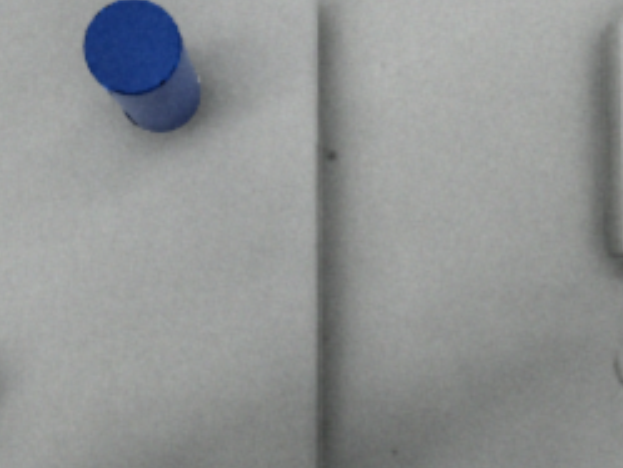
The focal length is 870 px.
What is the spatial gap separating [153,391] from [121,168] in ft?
0.149

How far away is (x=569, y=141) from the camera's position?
193mm

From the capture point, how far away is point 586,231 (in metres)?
0.192

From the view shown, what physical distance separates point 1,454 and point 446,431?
93 mm

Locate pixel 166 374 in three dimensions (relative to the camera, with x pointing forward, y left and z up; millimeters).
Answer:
(174, 29, -28)

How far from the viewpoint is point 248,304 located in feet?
0.575

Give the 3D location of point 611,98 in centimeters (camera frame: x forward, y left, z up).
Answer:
(18.9, -6.4, 2.9)

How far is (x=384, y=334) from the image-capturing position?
190 mm

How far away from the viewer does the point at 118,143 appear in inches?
6.90

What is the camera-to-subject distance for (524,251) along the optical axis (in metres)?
0.192

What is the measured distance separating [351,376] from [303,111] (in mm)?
58

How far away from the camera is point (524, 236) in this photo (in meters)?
0.192

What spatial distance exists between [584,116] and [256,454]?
0.102 metres

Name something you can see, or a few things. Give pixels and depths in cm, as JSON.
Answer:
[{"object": "blue cylinder peg", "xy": [151, 71], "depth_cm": 14.0}]

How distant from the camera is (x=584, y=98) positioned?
193 millimetres
